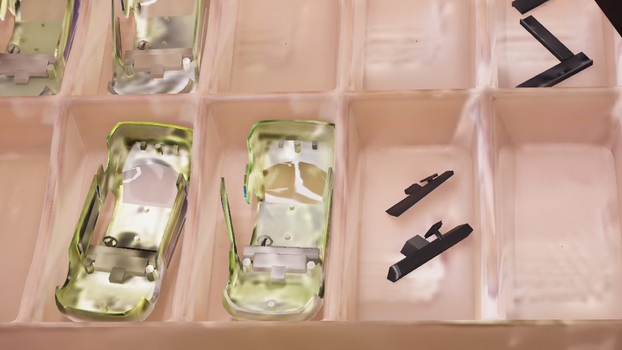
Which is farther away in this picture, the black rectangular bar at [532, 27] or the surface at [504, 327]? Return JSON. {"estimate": "black rectangular bar at [532, 27]"}
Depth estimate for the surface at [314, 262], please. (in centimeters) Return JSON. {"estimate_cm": 89.8}
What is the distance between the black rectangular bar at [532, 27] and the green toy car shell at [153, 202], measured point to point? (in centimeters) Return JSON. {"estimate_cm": 25.1}
